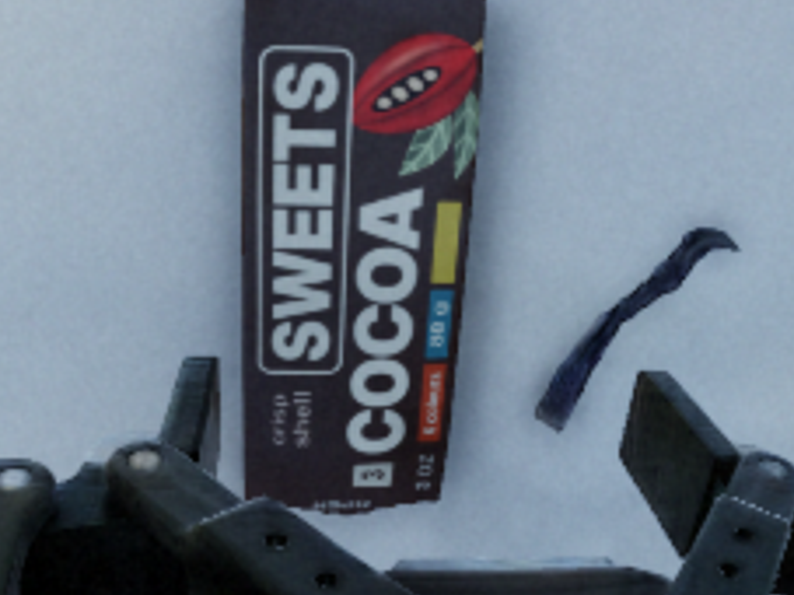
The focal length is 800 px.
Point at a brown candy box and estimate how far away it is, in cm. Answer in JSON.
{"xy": [337, 267], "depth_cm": 22.1}
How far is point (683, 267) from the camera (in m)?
0.24
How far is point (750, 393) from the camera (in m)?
0.26
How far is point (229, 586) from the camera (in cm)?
8.9
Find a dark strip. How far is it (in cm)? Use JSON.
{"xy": [568, 376], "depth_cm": 25.3}
